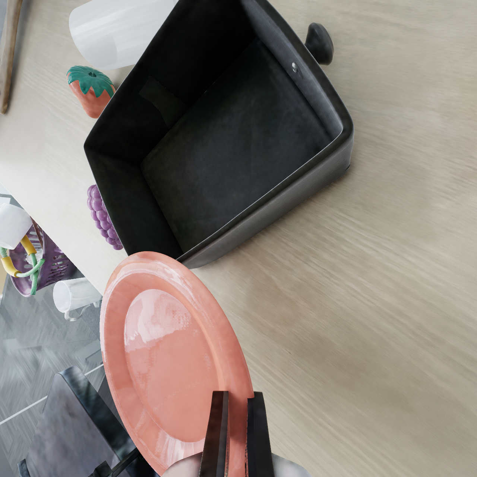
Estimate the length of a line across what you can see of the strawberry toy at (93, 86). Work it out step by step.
True size ≈ 4.3 cm
Edge pixels: (77, 97), (108, 77)
Size in the image = √((108 - 77)² + (97 - 77)²) = 37 px
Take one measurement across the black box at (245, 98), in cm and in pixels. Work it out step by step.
True size ≈ 19.4 cm
Edge pixels: (100, 195), (332, 40)
Size in the image = √((332 - 100)² + (195 - 40)²) = 279 px
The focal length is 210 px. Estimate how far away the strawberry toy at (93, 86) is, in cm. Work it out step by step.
Depth = focal length · true size / size in the image = 210 · 4.3 / 37 = 24.4 cm
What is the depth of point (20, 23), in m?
0.347
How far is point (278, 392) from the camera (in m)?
0.182
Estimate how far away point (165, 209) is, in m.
0.219
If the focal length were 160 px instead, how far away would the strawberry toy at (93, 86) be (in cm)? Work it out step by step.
Depth = focal length · true size / size in the image = 160 · 4.3 / 37 = 18.6 cm
